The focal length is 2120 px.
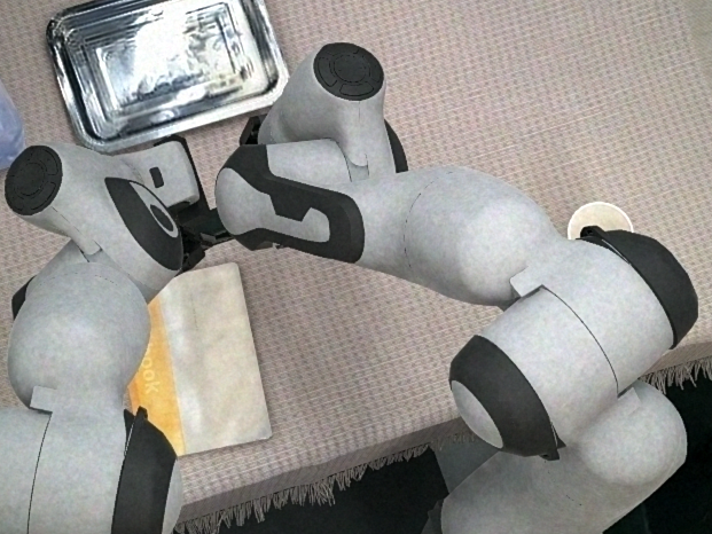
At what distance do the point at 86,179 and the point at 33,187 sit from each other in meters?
0.05

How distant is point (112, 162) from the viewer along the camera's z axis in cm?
208.2

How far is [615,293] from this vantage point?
5.528ft

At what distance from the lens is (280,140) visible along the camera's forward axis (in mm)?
2089

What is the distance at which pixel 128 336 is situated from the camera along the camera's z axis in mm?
1716

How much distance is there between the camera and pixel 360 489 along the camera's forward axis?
2918mm

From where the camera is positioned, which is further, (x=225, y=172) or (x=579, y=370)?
(x=225, y=172)

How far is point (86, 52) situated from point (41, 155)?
51.6 centimetres

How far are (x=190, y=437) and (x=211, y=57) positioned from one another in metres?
0.46

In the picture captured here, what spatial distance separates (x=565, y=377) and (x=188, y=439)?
0.77m

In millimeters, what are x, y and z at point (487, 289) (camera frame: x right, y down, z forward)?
(107, 18, 1715)

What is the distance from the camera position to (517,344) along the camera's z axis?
1.67m

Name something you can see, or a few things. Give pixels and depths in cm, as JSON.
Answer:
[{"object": "silver metal tray", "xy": [123, 73], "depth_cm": 247.5}]

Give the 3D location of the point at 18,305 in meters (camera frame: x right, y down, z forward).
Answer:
(-0.319, 0.036, 2.012)

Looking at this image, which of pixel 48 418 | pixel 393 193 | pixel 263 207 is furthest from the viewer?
pixel 263 207

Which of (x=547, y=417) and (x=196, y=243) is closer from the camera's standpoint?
(x=547, y=417)

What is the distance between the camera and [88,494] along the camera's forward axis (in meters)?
1.62

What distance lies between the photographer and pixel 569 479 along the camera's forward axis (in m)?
1.78
